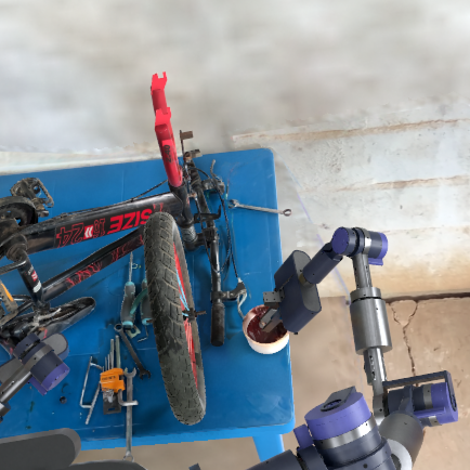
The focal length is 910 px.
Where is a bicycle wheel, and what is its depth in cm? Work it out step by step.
Pixel: (164, 259)
Opposite edges: (172, 216), (179, 421)
Size in pixels = √((179 - 172)² + (421 - 216)²) = 205 px
Physical size ≈ 40.4 cm
Depth = focal length · physical size / size in pixels = 910 · 40.4 / 205 = 179.3 cm
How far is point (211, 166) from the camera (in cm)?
239.9
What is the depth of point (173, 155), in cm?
188.0
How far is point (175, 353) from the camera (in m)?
1.67
